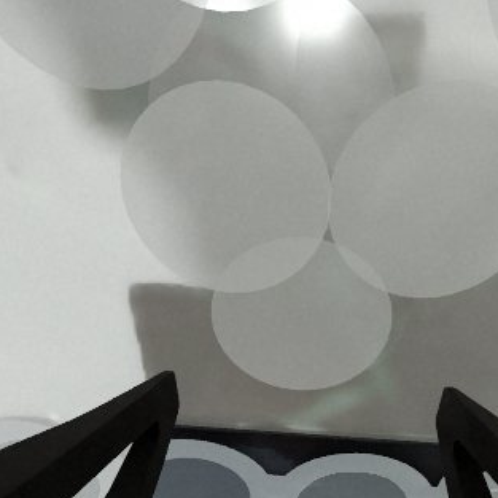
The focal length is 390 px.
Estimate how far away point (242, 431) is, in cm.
16.3
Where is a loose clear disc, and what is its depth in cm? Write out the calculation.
Pixel: (301, 341)
Endpoints: (211, 313), (391, 313)
Size in the image = 391 - 211 = 180 px
Actual size ≈ 6.1 cm
Depth = focal length × actual size / size in the image = 390 × 6.1 / 180 = 13.2 cm
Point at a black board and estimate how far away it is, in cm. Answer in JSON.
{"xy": [261, 447], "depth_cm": 16.7}
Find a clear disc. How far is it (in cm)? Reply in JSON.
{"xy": [221, 163], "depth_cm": 10.3}
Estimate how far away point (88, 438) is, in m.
0.073
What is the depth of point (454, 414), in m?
0.102
